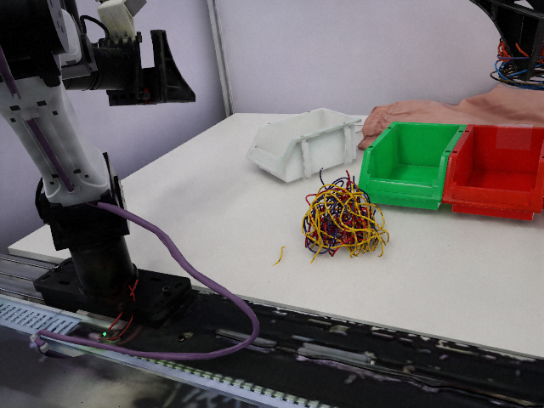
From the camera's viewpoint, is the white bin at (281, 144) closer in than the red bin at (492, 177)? no
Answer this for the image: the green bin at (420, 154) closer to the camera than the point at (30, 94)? no
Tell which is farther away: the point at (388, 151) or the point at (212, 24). point at (212, 24)
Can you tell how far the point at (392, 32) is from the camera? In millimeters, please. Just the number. 1123
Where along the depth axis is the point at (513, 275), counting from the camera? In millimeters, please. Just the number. 578
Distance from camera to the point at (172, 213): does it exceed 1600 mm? no
